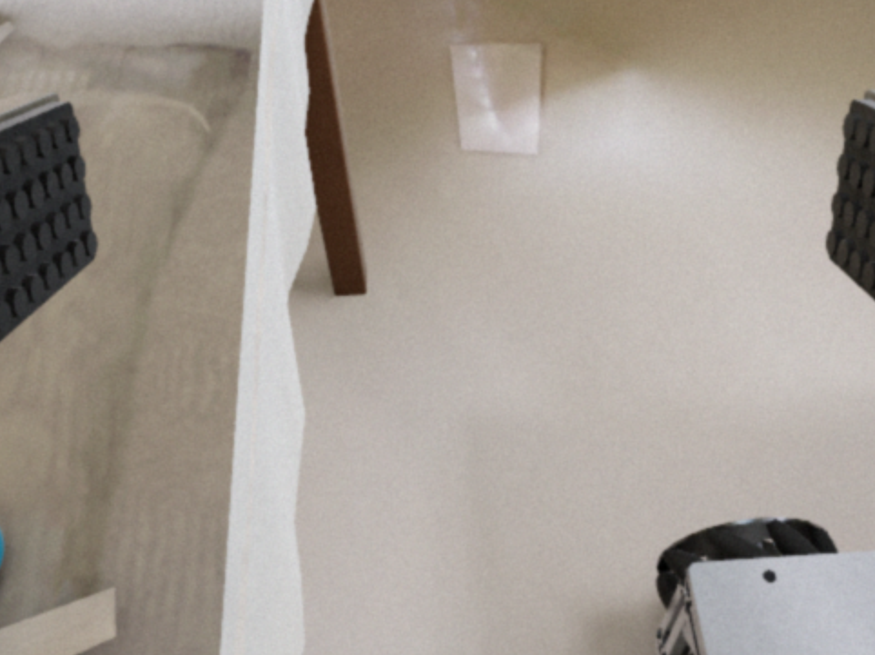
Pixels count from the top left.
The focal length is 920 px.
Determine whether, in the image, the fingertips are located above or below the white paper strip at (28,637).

Above.

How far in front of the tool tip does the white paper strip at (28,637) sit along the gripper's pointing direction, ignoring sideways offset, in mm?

About 72 mm.

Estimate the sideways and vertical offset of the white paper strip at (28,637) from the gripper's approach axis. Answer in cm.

Left by 12.0 cm, down by 15.3 cm.

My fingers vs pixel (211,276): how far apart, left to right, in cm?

Left by 9.4 cm.

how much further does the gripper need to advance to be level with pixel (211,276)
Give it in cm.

About 18.8 cm.

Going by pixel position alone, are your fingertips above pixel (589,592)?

Yes.

